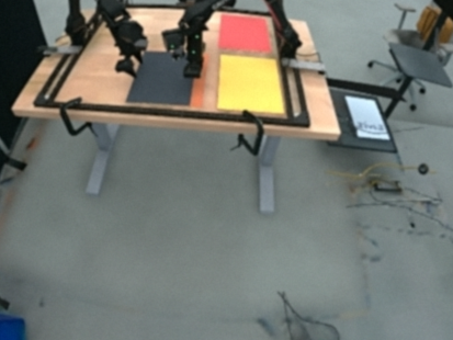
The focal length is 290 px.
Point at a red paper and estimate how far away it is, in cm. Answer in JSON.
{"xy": [236, 32], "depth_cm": 129.2}
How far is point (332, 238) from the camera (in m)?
1.520
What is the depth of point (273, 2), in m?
0.926
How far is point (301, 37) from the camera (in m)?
1.327
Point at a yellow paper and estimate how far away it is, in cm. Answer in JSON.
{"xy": [252, 92], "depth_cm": 104.0}
